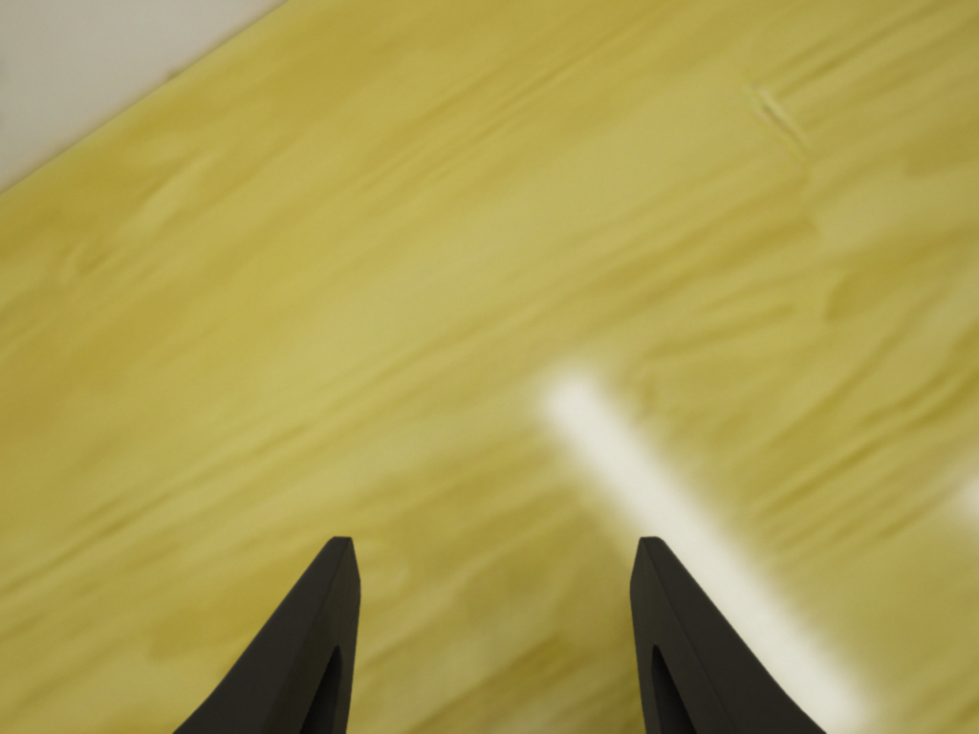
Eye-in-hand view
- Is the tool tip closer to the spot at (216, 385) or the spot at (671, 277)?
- The spot at (671, 277).
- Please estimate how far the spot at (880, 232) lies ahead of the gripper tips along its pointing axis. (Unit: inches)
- 4.8 inches.
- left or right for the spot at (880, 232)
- Right.
